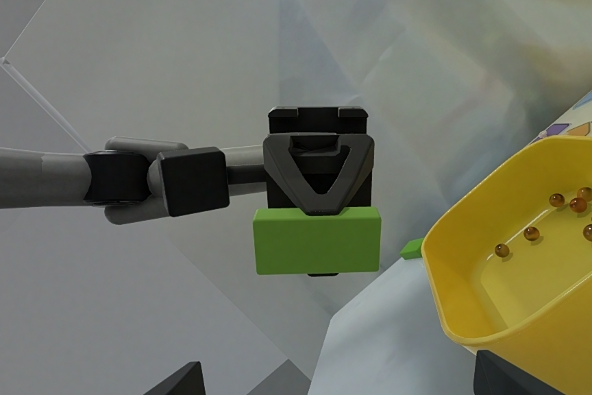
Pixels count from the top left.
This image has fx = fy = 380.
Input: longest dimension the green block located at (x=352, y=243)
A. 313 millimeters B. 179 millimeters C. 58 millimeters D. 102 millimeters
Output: C
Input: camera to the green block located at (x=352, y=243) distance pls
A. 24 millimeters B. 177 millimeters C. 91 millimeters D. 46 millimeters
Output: B
